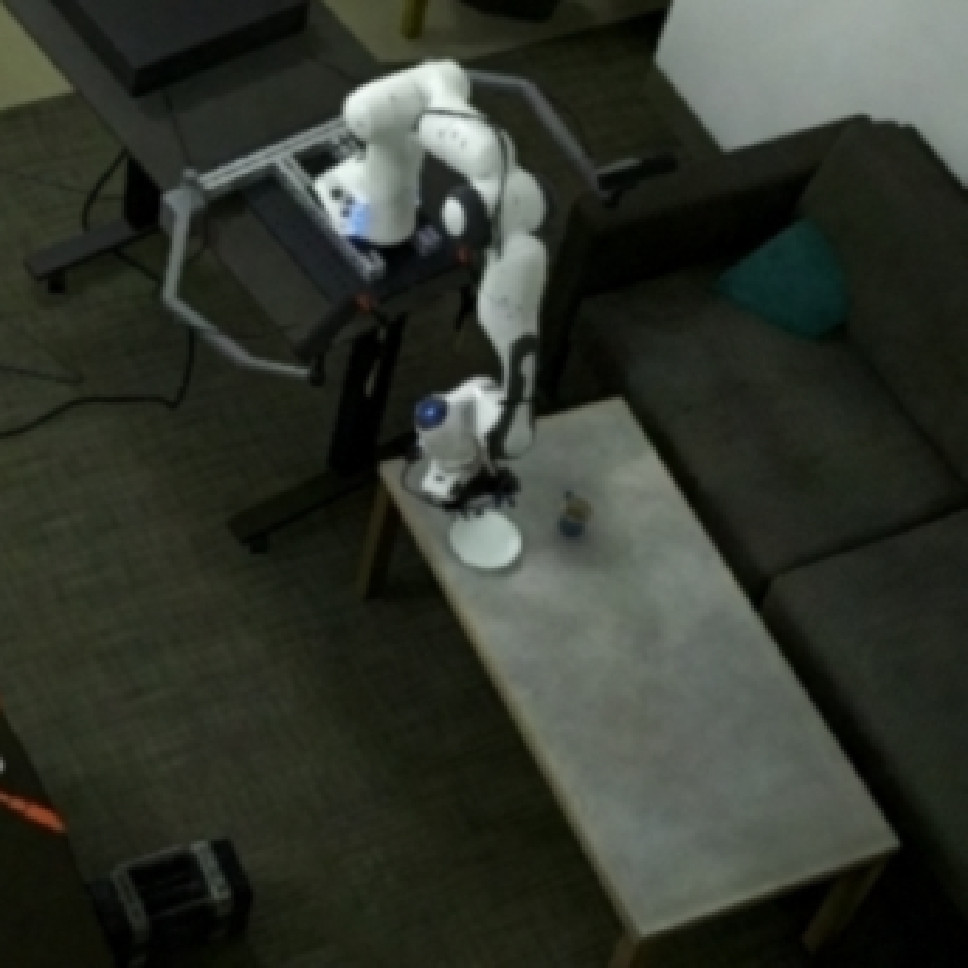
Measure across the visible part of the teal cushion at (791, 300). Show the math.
True size: about 22.7 cm
Opposite edges: (758, 250), (815, 337)
Size in pixels = sqrt((815 - 758)^2 + (337 - 250)^2) = 104 px
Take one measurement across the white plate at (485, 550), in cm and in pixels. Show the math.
True size: about 14.1 cm
Opposite edges: (450, 538), (520, 538)
Size in pixels = 520 - 450 = 70 px
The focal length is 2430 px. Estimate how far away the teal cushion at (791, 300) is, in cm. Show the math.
Distance = focal length * true size / size in pixels = 2430 * 22.7 / 104 = 530.4 cm
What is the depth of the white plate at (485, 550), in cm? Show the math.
Distance = focal length * true size / size in pixels = 2430 * 14.1 / 70 = 489.5 cm
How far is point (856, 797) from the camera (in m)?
4.537
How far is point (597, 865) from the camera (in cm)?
440.3
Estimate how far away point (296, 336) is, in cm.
469.7
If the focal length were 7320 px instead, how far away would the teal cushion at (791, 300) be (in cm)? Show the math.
Distance = focal length * true size / size in pixels = 7320 * 22.7 / 104 = 1597.7 cm
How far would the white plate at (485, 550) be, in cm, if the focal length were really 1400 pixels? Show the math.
Distance = focal length * true size / size in pixels = 1400 * 14.1 / 70 = 282.0 cm
